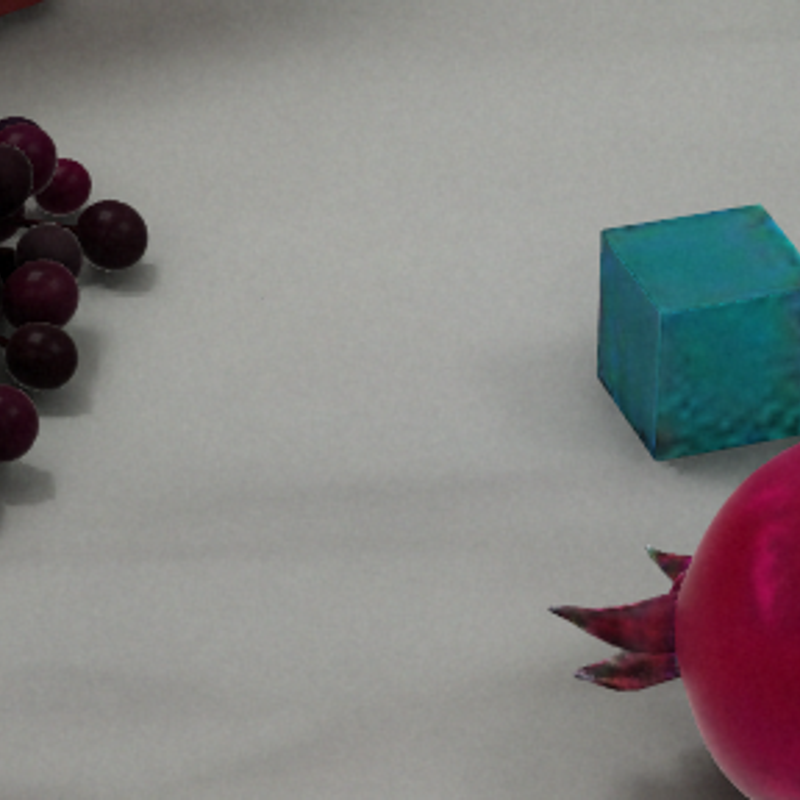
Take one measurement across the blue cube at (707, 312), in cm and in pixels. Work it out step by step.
Physical size ~ 5.7 cm
Opposite edges: (691, 213), (730, 449)
Size in the image = sqrt((730 - 691)**2 + (449 - 213)**2) = 239 px
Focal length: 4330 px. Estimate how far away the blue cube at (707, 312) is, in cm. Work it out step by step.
Distance from the camera = focal length * physical size / size in the image = 4330 * 5.7 / 239 = 103.3 cm
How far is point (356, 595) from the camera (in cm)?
95.2
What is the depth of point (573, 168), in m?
1.120
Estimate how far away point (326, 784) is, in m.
0.893
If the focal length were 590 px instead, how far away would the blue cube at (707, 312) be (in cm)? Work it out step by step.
Distance from the camera = focal length * physical size / size in the image = 590 * 5.7 / 239 = 14.1 cm
